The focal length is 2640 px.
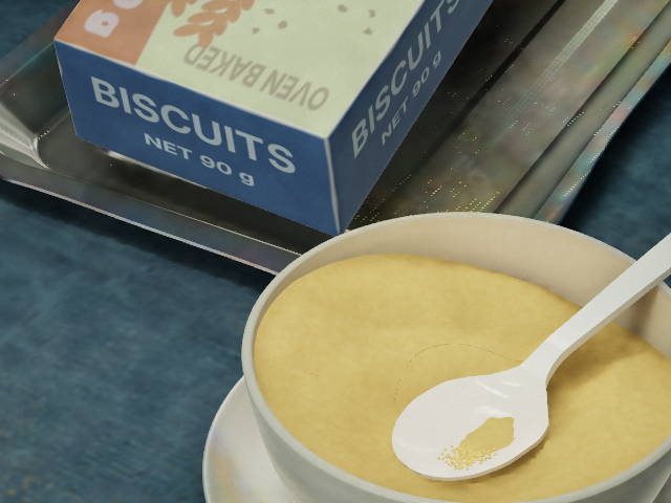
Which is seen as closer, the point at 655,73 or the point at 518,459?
the point at 518,459

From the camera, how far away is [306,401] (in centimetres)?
67.0

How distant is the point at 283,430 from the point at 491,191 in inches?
7.62

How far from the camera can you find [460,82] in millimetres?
866

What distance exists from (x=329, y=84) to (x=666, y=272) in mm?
118

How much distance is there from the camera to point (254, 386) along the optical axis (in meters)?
0.659

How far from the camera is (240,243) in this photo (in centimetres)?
77.3

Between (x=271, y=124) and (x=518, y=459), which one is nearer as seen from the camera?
(x=518, y=459)

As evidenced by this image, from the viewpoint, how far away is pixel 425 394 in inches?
26.62

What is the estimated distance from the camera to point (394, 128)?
30.72 inches

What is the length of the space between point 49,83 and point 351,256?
177 millimetres

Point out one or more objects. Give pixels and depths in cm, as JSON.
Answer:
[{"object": "off-white bowl", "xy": [570, 274], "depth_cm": 71.5}, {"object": "white spoon", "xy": [440, 427], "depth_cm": 67.2}]

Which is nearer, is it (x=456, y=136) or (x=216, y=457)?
(x=216, y=457)

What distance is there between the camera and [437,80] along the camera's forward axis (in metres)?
0.801

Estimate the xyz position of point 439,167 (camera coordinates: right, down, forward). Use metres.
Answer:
(0.033, -0.026, 0.827)

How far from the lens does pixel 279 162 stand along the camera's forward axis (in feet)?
2.480

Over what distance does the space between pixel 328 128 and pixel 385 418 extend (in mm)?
98

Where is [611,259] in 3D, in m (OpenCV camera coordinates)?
(0.074, 0.002, 0.705)
